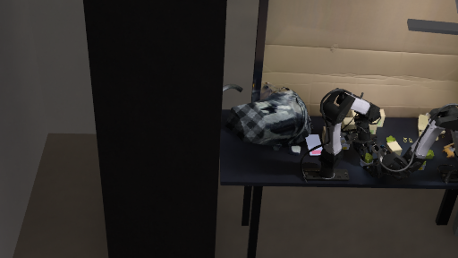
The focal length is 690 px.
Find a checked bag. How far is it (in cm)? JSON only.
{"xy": [277, 125], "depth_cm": 316.4}
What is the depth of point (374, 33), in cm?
312.0
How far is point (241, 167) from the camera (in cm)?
308.3
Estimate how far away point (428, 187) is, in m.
3.059
